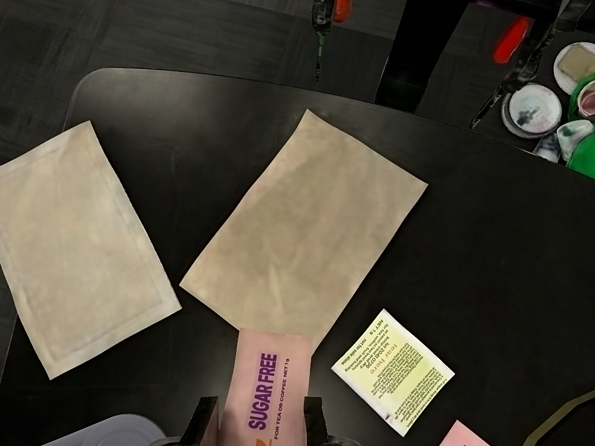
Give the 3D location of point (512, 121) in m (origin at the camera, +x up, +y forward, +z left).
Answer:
(0.318, 1.332, -0.670)

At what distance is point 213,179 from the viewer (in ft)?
1.058

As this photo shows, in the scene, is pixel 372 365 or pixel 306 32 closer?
pixel 372 365

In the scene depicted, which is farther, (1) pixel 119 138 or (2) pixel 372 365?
(1) pixel 119 138

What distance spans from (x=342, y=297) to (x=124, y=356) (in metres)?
0.163

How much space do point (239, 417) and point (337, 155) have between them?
0.659 feet

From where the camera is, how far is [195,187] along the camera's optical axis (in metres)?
0.322

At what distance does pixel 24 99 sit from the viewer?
4.693 feet

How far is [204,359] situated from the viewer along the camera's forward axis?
30.2cm

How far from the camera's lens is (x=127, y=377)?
0.302m

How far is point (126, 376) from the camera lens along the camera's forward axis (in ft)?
0.990

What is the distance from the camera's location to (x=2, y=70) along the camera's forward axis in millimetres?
1452

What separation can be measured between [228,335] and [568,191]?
0.268 metres

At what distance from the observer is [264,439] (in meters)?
0.174

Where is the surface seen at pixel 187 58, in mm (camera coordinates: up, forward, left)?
(553, 1425, 369)

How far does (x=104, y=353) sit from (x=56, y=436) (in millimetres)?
64

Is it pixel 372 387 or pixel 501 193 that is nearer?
pixel 372 387
